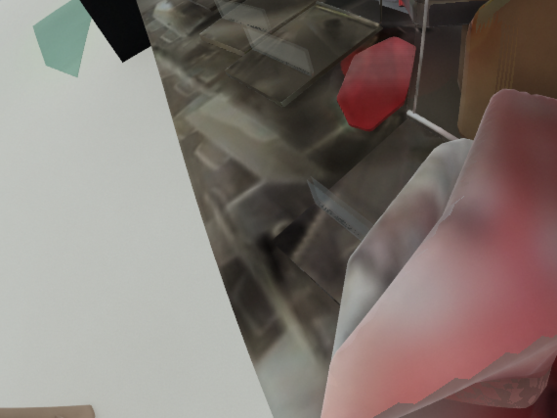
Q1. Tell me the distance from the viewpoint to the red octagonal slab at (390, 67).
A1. The depth is 7.5 inches.

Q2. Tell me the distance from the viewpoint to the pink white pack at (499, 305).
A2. The depth is 2.8 inches.

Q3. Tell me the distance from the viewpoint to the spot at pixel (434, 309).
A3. The depth is 3.0 inches.

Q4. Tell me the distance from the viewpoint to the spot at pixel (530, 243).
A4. The depth is 3.0 inches.

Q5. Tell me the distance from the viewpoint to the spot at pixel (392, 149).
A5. The depth is 6.3 inches.

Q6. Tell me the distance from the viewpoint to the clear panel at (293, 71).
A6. The depth is 8.0 inches.

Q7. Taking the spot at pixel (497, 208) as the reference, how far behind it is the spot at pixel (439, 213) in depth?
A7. Estimated 1.4 inches.

